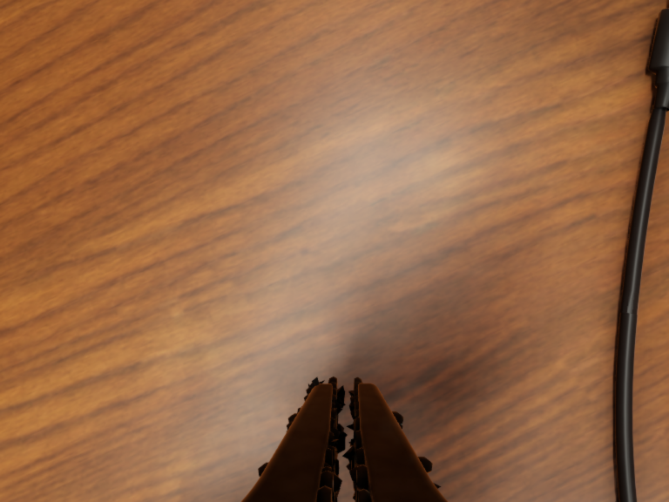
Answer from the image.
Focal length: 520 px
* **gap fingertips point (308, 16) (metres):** 0.125
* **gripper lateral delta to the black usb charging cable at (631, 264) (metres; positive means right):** 0.080
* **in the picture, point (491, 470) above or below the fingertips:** below
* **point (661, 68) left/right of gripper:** right
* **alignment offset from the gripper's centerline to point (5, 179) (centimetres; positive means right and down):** [-10.8, -1.4]
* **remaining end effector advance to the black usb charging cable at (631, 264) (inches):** 2.2
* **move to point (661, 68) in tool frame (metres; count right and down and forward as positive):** [0.091, -0.047, 0.089]
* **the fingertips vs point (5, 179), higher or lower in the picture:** lower
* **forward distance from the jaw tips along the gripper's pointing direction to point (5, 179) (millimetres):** 82
